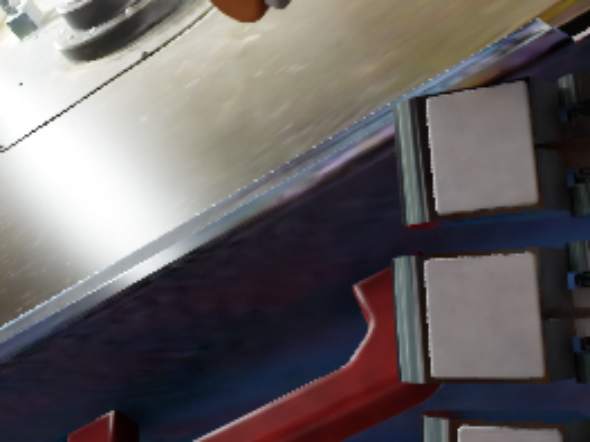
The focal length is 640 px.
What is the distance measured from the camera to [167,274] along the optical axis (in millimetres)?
254

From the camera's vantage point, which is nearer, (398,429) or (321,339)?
(321,339)

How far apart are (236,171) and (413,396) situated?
17.8 centimetres

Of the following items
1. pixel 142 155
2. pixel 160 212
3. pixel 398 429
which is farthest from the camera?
pixel 142 155

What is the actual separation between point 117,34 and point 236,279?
0.43 meters

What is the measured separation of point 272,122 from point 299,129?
27 mm

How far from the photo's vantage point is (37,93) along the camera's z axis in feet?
2.17

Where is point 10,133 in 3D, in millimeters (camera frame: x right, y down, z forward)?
(-280, -85, 613)

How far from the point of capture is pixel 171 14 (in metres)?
0.62

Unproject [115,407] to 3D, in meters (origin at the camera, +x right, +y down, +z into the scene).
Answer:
(-0.085, 0.088, 0.292)

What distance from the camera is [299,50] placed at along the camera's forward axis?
43.8 cm

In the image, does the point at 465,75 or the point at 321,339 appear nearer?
the point at 465,75

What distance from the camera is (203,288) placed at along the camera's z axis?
0.26m

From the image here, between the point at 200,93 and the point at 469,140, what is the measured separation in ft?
1.16

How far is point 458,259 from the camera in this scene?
141mm

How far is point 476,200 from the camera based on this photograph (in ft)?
0.46

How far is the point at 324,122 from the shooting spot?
1.186ft
